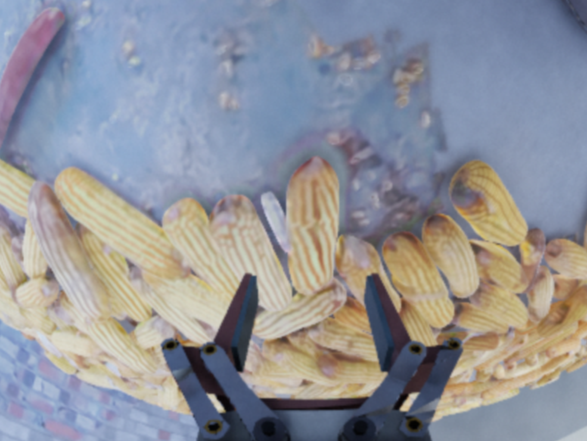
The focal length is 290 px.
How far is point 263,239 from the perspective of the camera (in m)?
0.273

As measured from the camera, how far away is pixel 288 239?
26.4cm

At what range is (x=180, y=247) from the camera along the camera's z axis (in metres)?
0.266

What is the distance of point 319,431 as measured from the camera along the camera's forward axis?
77mm

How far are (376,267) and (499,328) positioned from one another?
34.6 centimetres

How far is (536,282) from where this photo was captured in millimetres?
314

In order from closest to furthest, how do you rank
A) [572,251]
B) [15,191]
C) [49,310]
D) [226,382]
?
[226,382] → [15,191] → [572,251] → [49,310]

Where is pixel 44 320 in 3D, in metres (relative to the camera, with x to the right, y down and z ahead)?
(-0.600, 0.228, 0.486)

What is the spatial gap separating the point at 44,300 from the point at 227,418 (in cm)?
46.9

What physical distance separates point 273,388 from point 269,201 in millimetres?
587

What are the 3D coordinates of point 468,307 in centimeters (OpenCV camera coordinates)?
(26.9, 13.2, 37.6)

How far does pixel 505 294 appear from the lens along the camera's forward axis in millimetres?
346

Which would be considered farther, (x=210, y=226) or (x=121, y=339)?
(x=121, y=339)

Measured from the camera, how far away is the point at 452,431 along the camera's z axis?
4.087 ft

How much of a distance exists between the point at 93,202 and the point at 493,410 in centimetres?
208.8

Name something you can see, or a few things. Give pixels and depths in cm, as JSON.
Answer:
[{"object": "yellow ear", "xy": [77, 185], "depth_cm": 23.1}, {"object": "yellow corn cob", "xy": [412, 255], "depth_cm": 27.5}]

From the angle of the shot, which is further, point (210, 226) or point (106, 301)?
point (106, 301)

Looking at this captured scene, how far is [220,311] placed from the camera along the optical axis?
361 millimetres
